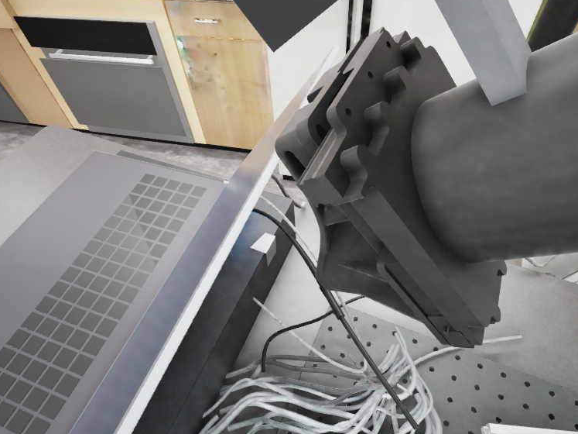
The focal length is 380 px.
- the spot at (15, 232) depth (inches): 18
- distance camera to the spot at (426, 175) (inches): 4
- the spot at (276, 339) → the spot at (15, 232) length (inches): 14
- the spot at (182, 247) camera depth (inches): 17
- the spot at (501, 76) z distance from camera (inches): 4
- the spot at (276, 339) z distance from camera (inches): 20
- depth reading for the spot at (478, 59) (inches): 4
